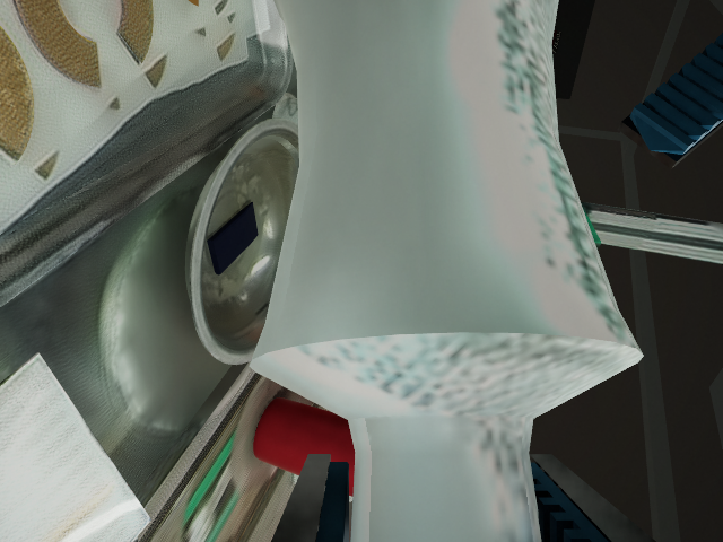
1. What margin of depth does the metal tray near <172, 146> have over the golden-brown c-shaped ring near <46, 12> (cm)?
8.8 cm
2. What margin of depth does the point at <45, 88> have over the point at <376, 418> (cm)?
17.6 cm
3. depth check: the point at <32, 437> beyond the dark blue block near <237, 232>? True or false?
false
4. Would you say the point at <26, 401> is behind the point at <234, 302>, depth-wise, from the camera's view? True or false?
false
5. what depth is the point at <159, 62> at
Give it in cm.
30.5 cm
6. Could you work out the distance between the metal tray near <172, 146> and the golden-brown c-shaped ring near <46, 12> (cm)?
10.0 cm
7. Say the depth of the point at <159, 121>. Give it in cm.
31.6 cm
8. How much is the distance from the dark blue block near <237, 232> to the point at <26, 401> (cm)?
22.9 cm
